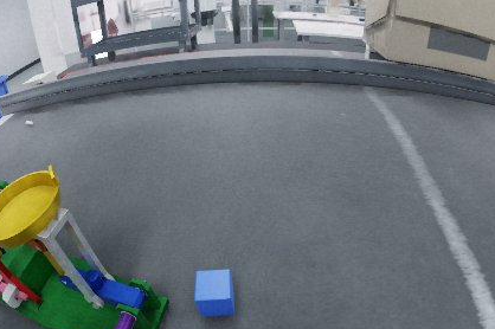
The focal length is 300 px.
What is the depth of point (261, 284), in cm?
32.6
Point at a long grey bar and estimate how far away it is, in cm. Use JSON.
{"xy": [8, 109], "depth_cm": 78.3}
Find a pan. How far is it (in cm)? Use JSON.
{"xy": [14, 221], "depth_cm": 18.9}
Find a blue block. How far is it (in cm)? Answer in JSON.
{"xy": [212, 294], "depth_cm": 27.3}
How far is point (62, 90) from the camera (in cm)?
76.4
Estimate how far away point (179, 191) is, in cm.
44.6
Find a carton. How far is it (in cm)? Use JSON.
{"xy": [400, 15], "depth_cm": 63.2}
